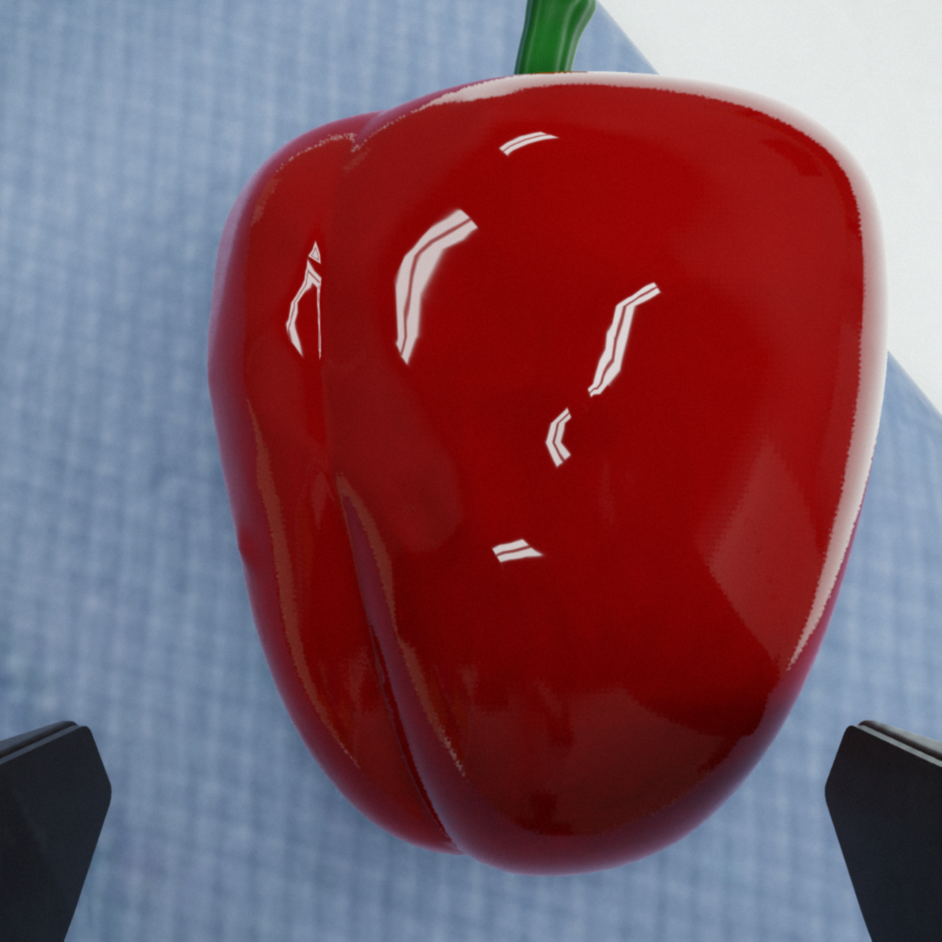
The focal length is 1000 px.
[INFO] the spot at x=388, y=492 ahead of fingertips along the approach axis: 10 mm.
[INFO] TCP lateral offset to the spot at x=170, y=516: Left: 47 mm.
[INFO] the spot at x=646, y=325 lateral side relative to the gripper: Right.
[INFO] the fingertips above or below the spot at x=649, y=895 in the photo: Above.
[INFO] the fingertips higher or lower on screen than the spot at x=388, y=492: Lower.
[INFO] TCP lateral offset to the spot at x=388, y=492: Left: 7 mm.
